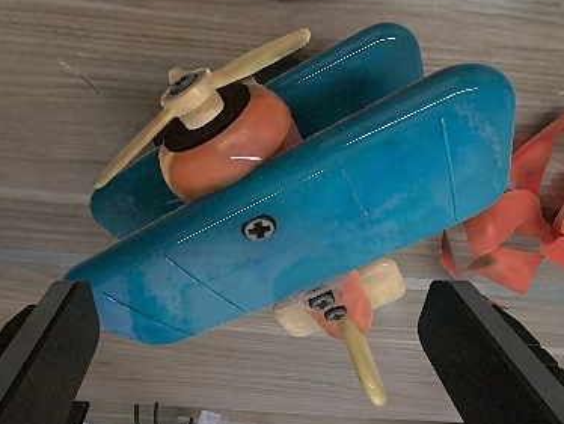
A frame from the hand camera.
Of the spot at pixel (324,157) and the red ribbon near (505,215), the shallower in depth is the spot at pixel (324,157).
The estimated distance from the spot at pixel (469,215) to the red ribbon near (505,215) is 190 millimeters.
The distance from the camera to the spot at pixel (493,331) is 76 millimeters.
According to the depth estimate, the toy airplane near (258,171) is 147 millimeters from the camera.
